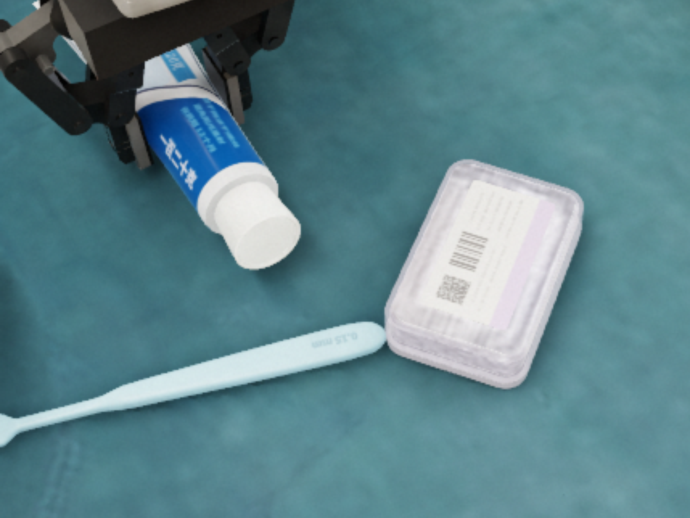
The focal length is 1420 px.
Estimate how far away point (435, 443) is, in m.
0.59
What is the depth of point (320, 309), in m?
0.62
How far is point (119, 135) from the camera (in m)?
0.63
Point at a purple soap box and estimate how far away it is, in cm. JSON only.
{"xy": [449, 282], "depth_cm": 60.5}
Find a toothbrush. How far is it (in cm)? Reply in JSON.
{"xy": [229, 377], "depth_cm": 59.6}
